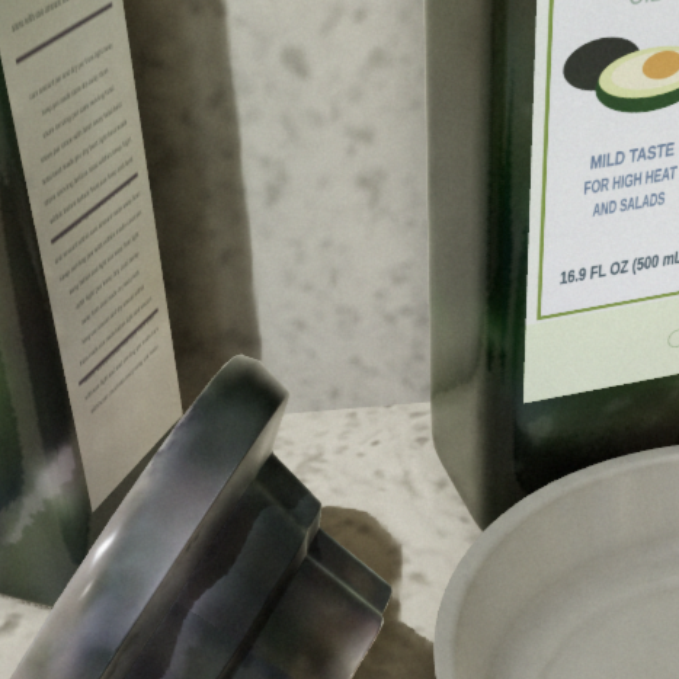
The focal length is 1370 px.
Query: What's the extra depth of the point at (217,67) beyond the point at (370,675)?
A: 43 mm B: 80 mm
Result: A
Query: depth of the point at (214,515)
A: 745 mm B: 219 mm C: 1374 mm D: 404 mm
Result: B
Query: Estimate how far from the lens the point at (393,448) is.
A: 80 mm B: 169 mm C: 358 mm
Result: C
Query: Looking at this photo, is the point at (605,593) farther from the camera than the point at (266,541)?
A: Yes B: No
Result: A
Query: Distance between the point at (266,541) and the point at (370,675) please
A: 69 mm B: 42 mm C: 26 mm D: 16 mm
Result: A
Query: Compute the depth of the point at (391,570) in camera coordinates.
A: 315 mm B: 478 mm
Result: A
